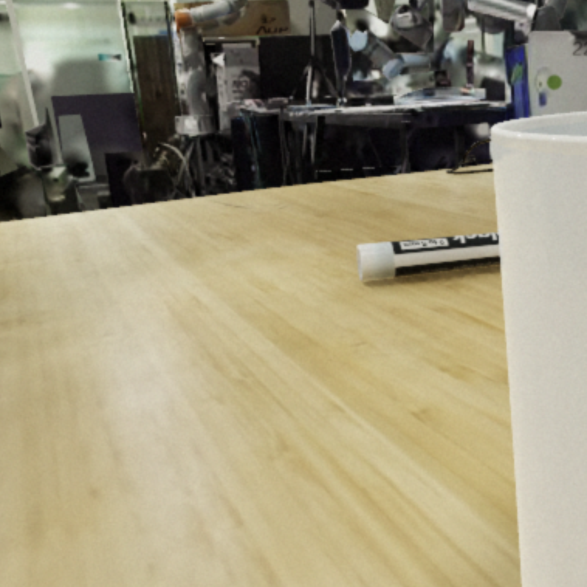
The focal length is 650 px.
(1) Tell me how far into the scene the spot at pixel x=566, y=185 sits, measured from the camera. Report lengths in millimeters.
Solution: About 51 mm.
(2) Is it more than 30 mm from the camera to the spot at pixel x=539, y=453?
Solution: Yes.
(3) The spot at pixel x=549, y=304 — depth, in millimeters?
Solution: About 58 mm.
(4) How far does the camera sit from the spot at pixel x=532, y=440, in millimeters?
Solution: About 68 mm.
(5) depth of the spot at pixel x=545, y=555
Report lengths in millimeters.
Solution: About 69 mm.
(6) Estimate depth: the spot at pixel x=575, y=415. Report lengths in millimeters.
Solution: About 58 mm.
